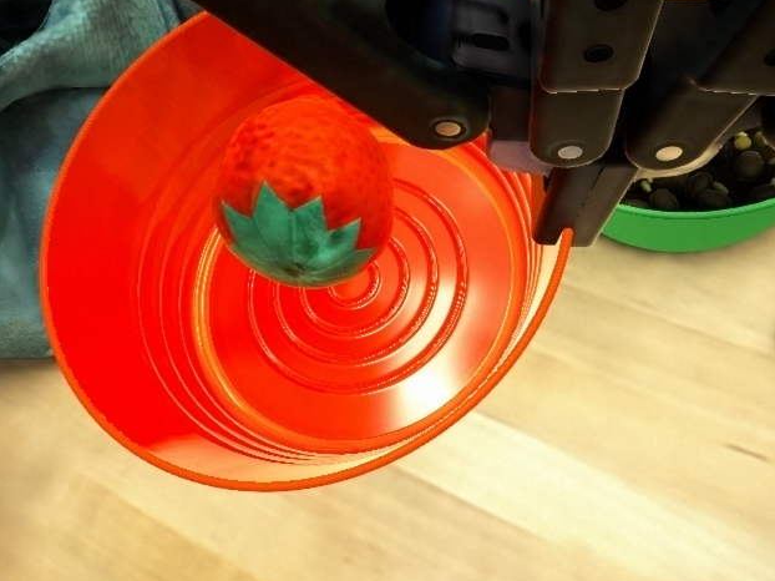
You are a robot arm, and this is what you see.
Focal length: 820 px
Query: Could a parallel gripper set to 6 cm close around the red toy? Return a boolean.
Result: true
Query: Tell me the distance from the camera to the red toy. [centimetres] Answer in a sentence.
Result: The distance from the camera to the red toy is 17.9 cm.
